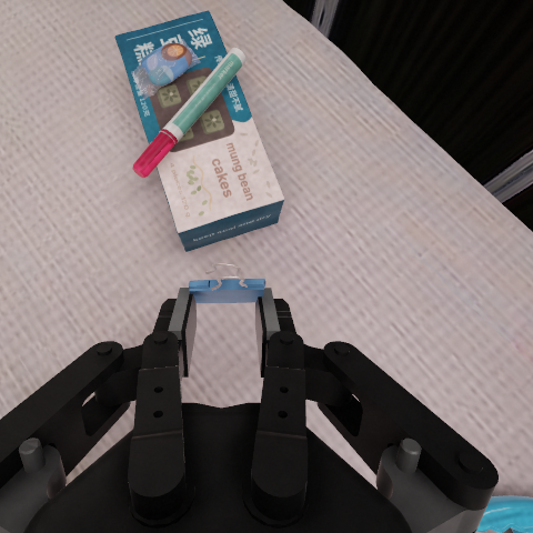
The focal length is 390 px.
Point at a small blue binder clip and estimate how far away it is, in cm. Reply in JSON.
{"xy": [230, 289], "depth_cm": 16.1}
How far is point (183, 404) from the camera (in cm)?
11.3
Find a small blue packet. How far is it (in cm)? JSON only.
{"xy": [169, 60], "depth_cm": 34.3}
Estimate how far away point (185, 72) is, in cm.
35.5
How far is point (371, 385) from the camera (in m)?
0.117
